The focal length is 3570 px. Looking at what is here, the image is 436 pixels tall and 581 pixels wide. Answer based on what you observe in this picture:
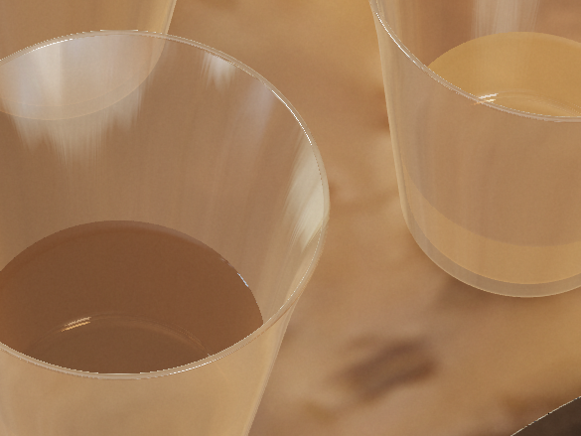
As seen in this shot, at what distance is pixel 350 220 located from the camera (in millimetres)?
759

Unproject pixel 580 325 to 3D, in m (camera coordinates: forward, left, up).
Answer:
(0.747, -0.060, -0.022)

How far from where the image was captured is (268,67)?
78.0 centimetres

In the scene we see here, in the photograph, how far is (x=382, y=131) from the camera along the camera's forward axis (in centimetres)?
77.2

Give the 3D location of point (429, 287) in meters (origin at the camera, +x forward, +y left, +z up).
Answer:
(0.750, -0.029, -0.015)

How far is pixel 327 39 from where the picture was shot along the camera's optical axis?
78.5 cm

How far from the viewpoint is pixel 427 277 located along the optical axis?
29.59 inches

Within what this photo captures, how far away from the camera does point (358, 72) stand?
0.78 m

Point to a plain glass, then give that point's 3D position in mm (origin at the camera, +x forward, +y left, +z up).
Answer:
(144, 280), at (709, 29, -12)

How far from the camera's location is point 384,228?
0.76m

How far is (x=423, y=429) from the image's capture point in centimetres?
73.1
